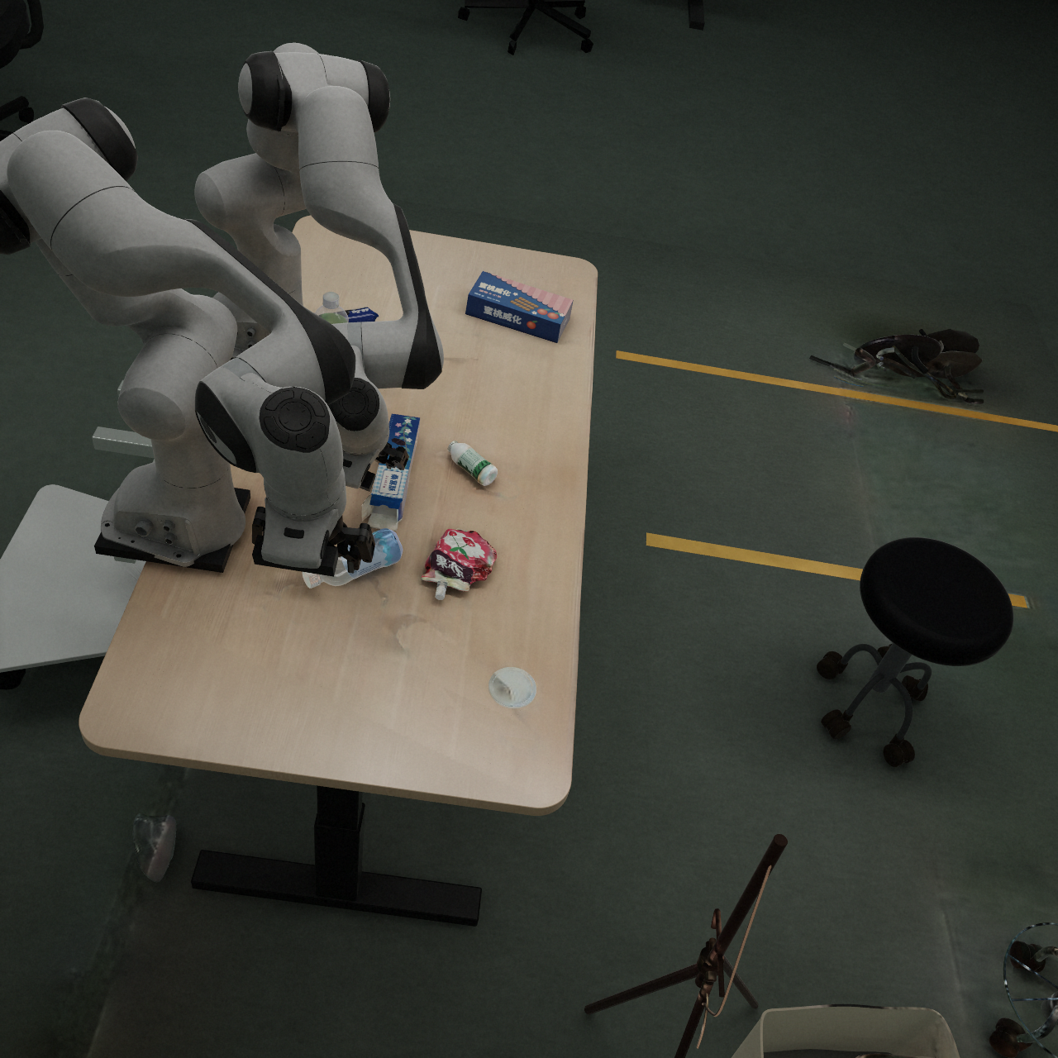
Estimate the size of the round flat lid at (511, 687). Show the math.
True span ≈ 7.4 cm
Endpoints: (488, 687), (536, 687)
Span in pixels = 536 - 488 = 48 px
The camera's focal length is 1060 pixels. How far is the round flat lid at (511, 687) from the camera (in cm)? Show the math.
Distance = focal length * true span / span in pixels = 1060 * 7.4 / 48 = 163.4 cm
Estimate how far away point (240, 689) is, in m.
1.566
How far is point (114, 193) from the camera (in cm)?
112.1
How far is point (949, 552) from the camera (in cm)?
230.1
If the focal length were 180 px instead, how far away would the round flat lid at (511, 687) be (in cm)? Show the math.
Distance = focal length * true span / span in pixels = 180 * 7.4 / 48 = 27.8 cm
